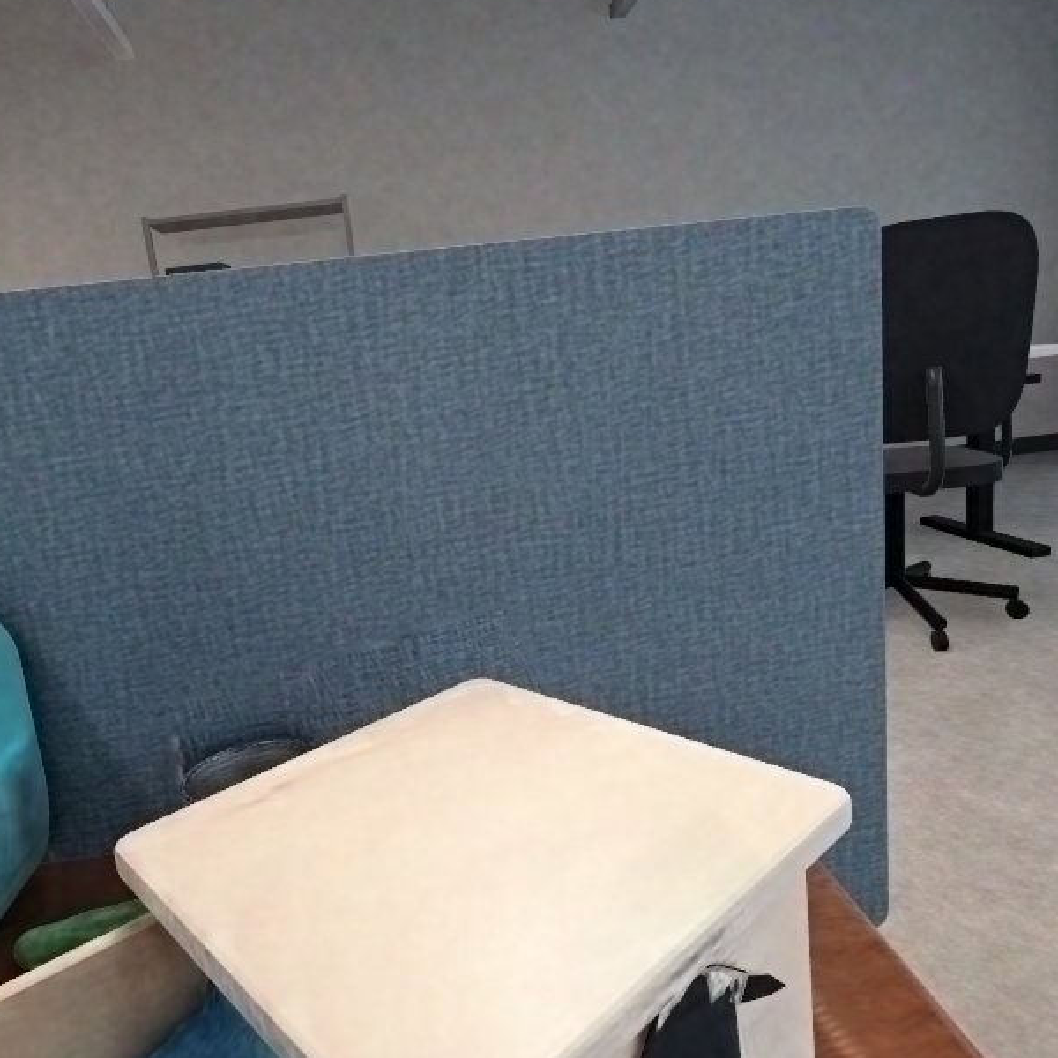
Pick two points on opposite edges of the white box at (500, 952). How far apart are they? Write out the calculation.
True span: about 17.9 cm
Edge pixels: (148, 908), (810, 991)
Apparent span = sqrt((810 - 148)^2 + (991 - 908)^2) = 667 px
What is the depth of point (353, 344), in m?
0.392
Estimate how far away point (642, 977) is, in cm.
16.5
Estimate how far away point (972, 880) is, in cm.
131.4
